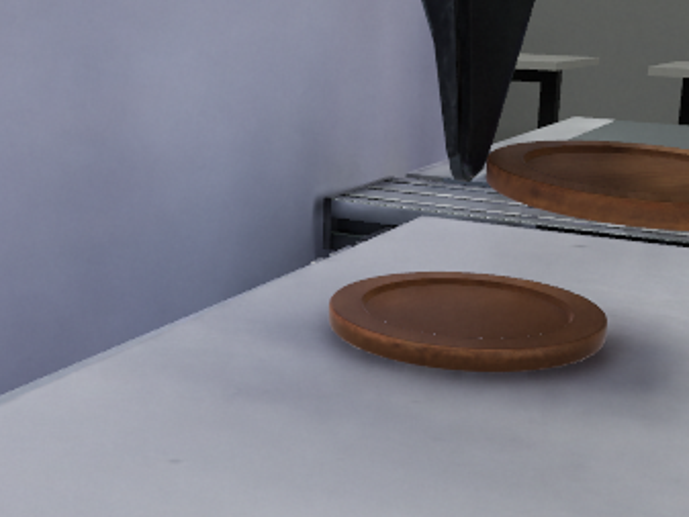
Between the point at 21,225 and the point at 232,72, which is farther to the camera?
the point at 232,72

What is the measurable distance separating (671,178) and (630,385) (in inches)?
2.45

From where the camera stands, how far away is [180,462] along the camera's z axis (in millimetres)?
230

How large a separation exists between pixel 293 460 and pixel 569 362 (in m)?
0.106

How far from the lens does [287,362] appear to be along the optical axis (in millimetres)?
298

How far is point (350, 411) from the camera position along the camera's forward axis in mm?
263

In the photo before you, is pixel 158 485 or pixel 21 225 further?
pixel 21 225

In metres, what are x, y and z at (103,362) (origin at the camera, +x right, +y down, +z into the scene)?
(-0.070, 0.030, 0.293)

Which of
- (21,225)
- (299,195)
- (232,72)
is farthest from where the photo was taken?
(299,195)

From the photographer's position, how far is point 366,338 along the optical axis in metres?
0.306

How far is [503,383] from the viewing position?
28.7 centimetres

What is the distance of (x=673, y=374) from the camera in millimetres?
298

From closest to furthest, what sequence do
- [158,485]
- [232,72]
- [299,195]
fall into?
[158,485], [232,72], [299,195]

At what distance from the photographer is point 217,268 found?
18.99 inches

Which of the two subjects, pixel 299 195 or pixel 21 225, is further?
pixel 299 195

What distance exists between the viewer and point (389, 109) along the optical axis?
0.642m

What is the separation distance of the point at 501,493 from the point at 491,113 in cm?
13.0

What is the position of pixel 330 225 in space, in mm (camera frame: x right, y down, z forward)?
(-8, -19, 567)

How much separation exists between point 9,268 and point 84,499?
16.6cm

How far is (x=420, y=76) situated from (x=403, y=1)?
6.0 centimetres

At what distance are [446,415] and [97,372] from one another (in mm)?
99

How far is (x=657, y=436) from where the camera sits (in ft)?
0.832

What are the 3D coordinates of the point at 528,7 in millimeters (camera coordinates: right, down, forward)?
(59, -81, 320)
